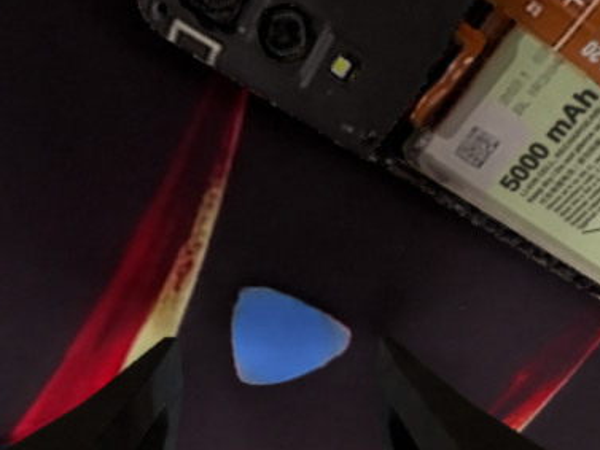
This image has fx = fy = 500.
[INFO] the blue pry pick at pixel <296, 328> observed depth: 12 cm
[INFO] dist the spot at pixel <440, 31> to the spot at pixel <11, 256>: 10 cm
[INFO] real distance the spot at pixel <241, 422> to the blue pry pick at pixel <296, 328>: 4 cm
[INFO] the spot at pixel <231, 328> observed depth: 12 cm
[INFO] distance camera to the spot at pixel <500, 204>: 10 cm
[INFO] the spot at pixel <241, 422> range from camera: 14 cm
